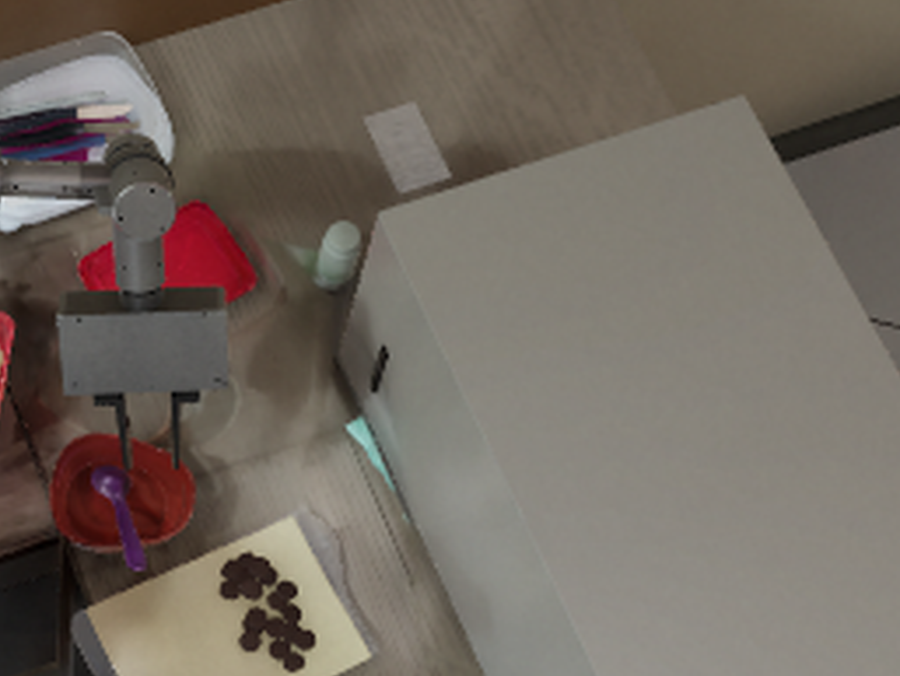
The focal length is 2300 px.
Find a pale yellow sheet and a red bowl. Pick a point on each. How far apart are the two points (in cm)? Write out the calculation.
Pale yellow sheet: pixel (148, 674), depth ≈ 223.6 cm
Red bowl: pixel (89, 509), depth ≈ 229.0 cm
Difference across the image ≈ 16.8 cm
Depth difference = 229.0 - 223.6 = 5.4 cm
Distance = √(difference across the image² + depth difference²) = √(16.8² + 5.4²) = 17.6 cm
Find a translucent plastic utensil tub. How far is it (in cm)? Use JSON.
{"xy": [19, 75], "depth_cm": 247.0}
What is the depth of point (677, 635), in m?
1.95
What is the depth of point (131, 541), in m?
2.21
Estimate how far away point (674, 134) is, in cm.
215.3
